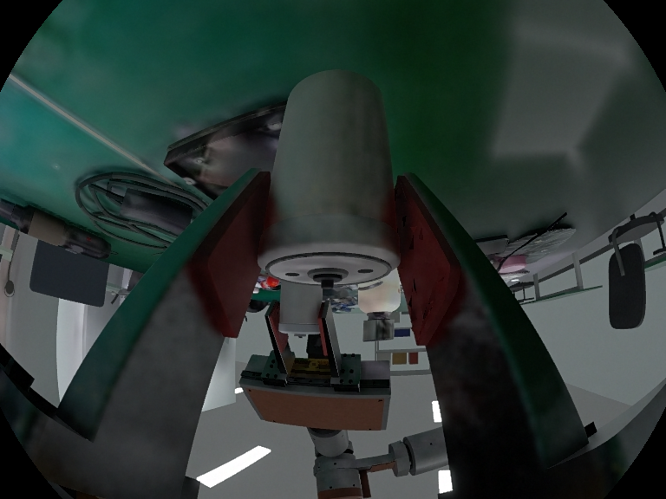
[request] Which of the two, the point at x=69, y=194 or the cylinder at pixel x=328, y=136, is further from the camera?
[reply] the point at x=69, y=194
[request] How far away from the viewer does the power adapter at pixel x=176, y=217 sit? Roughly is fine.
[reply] 23 centimetres
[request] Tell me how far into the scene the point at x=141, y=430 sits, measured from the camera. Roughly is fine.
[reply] 2 centimetres
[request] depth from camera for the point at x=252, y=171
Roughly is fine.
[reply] 7 centimetres
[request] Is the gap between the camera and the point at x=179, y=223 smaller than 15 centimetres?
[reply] no
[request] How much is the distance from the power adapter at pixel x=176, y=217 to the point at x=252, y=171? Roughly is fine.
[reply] 22 centimetres
